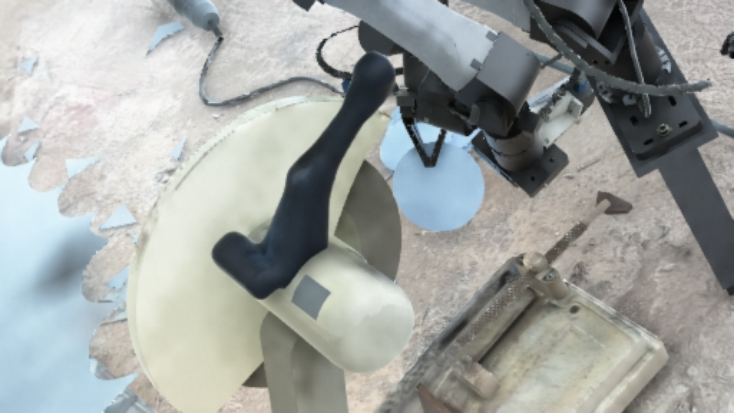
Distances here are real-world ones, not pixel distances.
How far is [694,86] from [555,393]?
0.424 meters

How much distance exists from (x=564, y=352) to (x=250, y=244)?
0.411m

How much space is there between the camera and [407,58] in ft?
5.962

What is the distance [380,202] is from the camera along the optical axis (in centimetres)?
159.0

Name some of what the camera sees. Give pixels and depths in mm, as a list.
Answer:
- light blue round metal disc [447,191]: 1869 mm
- blue scrap [168,29]: 2582 mm

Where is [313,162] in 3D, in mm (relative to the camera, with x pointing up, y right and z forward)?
(41, -51, 1388)

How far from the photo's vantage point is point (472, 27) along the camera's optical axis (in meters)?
1.529

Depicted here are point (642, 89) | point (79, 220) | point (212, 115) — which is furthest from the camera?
point (212, 115)

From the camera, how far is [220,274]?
4.892ft

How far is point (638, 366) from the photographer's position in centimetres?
159.5

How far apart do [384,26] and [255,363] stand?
0.381 metres

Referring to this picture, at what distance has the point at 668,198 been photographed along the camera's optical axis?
1783 mm

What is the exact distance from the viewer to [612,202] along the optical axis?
5.552ft

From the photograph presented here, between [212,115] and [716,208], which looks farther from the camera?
[212,115]

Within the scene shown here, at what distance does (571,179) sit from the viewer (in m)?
1.883

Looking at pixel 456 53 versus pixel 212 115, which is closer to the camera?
pixel 456 53

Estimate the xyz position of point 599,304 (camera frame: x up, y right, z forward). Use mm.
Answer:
(-112, 265, 1667)

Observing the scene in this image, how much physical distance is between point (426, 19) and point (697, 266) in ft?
1.491
